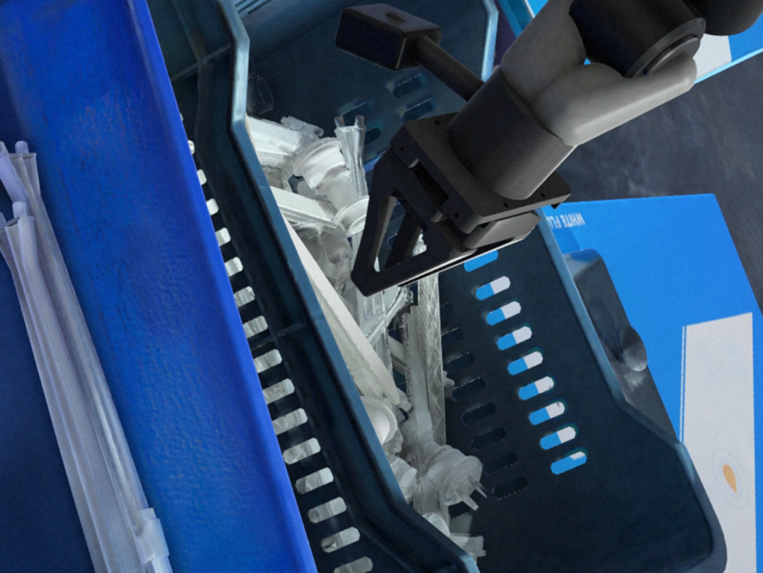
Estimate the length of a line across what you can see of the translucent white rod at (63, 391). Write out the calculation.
Actual span ≈ 1.7 cm
Edges: (45, 397), (80, 386)
Span in pixels = √((80 - 45)² + (397 - 386)²) = 37 px
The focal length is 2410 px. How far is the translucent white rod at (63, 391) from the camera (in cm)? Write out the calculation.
Distance = focal length · actual span / span in pixels = 2410 · 1.7 / 37 = 110.7 cm
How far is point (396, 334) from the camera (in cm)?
178.6
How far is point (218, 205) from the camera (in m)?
1.421
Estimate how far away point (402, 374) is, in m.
1.744
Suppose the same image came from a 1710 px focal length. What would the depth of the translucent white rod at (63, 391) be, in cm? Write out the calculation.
Distance = focal length · actual span / span in pixels = 1710 · 1.7 / 37 = 78.6 cm
